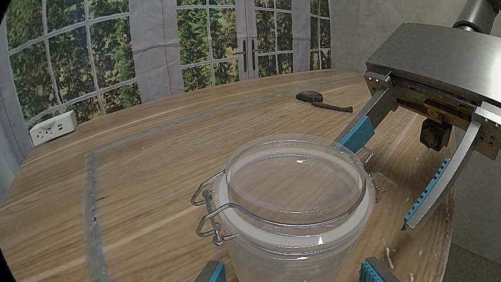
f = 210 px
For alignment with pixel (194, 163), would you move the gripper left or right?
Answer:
left
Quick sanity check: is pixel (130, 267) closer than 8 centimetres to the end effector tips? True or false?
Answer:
false
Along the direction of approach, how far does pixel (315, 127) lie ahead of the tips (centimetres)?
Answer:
26.6 centimetres
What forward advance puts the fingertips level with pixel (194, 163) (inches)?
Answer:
6.2 inches
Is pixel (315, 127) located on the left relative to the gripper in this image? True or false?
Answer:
false
